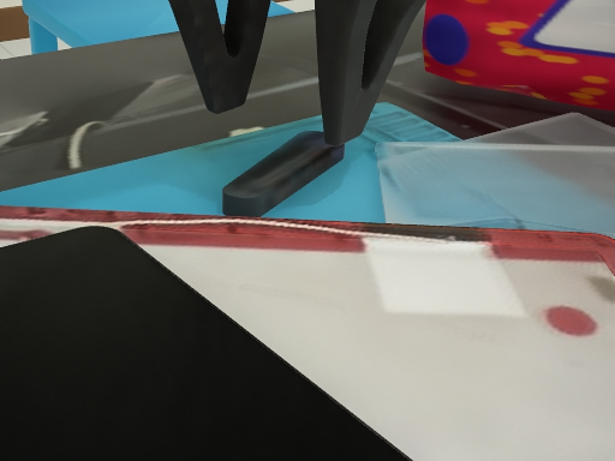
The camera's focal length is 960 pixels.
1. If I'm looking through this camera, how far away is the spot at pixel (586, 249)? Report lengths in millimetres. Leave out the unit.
228
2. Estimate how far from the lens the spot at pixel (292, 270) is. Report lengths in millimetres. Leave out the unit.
207
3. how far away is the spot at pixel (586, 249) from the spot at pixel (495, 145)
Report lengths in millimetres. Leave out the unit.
74
